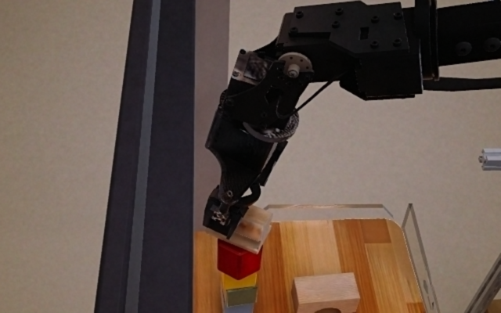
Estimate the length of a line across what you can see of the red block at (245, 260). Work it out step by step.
Real span ≈ 3.9 cm
Edge pixels: (216, 257), (261, 263)
Apparent span = √((261 − 216)² + (263 − 257)²) = 45 px
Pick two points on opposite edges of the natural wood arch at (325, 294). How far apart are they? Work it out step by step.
Real span ≈ 6.6 cm
Edge pixels: (292, 297), (358, 292)
Apparent span = √((358 − 292)² + (297 − 292)²) = 66 px
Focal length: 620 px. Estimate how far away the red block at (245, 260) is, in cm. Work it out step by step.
Depth = focal length × real span ÷ apparent span = 620 × 3.9 ÷ 45 = 53.7 cm
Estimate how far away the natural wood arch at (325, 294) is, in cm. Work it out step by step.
Depth = focal length × real span ÷ apparent span = 620 × 6.6 ÷ 66 = 62.0 cm
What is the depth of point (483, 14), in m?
0.335
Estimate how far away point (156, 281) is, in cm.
22.7
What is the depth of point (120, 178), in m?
0.215
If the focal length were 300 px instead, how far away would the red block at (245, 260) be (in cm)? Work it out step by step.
Depth = focal length × real span ÷ apparent span = 300 × 3.9 ÷ 45 = 26.0 cm
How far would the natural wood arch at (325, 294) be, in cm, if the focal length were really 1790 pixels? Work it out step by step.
Depth = focal length × real span ÷ apparent span = 1790 × 6.6 ÷ 66 = 179.0 cm
